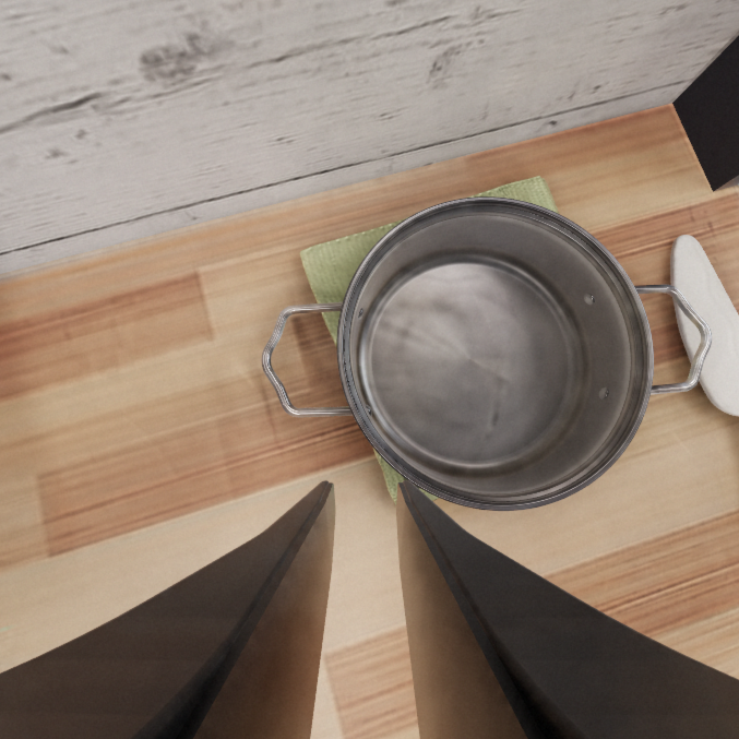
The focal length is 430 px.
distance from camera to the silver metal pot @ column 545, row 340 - 6.4 inches
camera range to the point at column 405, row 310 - 6.4 inches
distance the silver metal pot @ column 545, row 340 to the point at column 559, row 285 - 0.8 inches
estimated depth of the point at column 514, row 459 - 6.2 inches
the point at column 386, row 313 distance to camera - 6.4 inches
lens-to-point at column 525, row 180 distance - 6.9 inches
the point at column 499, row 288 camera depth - 6.5 inches
